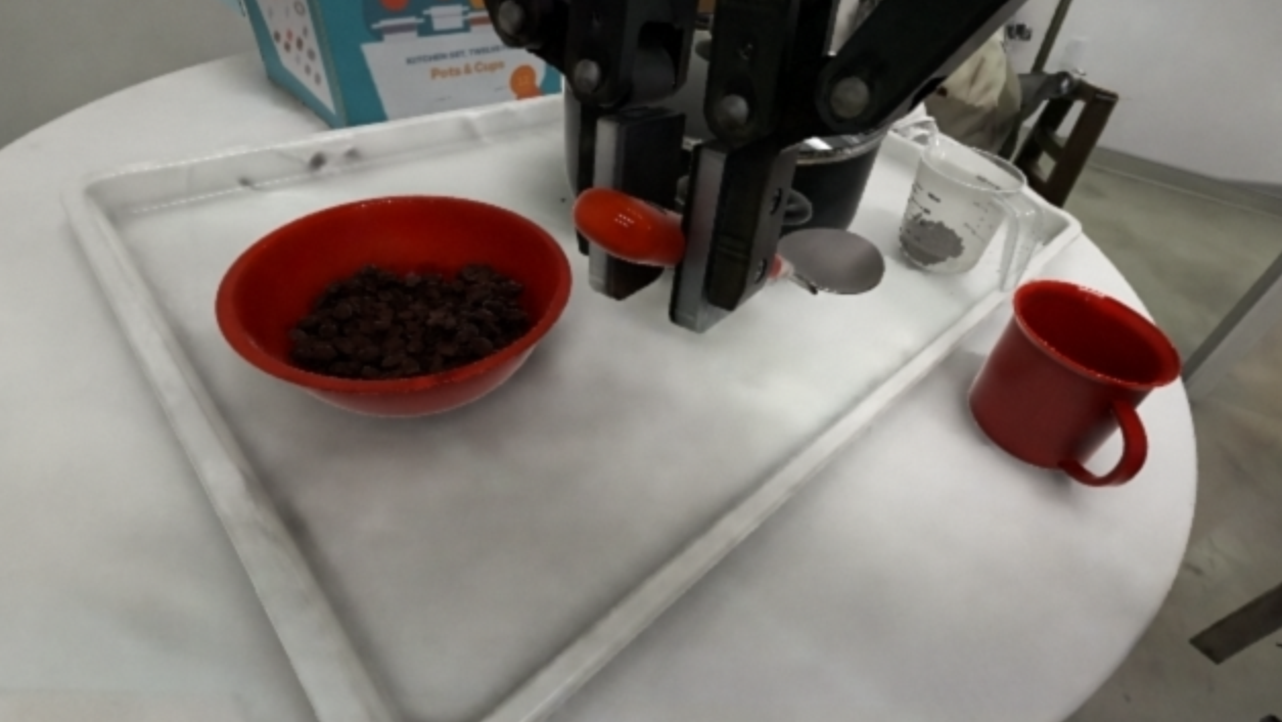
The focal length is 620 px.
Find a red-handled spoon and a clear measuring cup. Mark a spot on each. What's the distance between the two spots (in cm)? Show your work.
Red-handled spoon: at (641, 228), depth ≈ 10.2 cm
Clear measuring cup: at (933, 230), depth ≈ 48.8 cm
Offset in the image plane ≈ 18.8 cm
Depth offset = 48.8 − 10.2 = 38.6 cm
Straight-line distance = √(offset in the image plane² + depth offset²) = √(18.8² + 38.6²) = 42.9 cm
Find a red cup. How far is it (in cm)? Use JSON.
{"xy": [1051, 377], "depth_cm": 33.7}
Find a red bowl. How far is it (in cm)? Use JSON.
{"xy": [293, 254], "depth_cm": 33.6}
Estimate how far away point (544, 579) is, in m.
0.268
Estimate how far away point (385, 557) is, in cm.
26.4
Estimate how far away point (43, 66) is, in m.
0.637
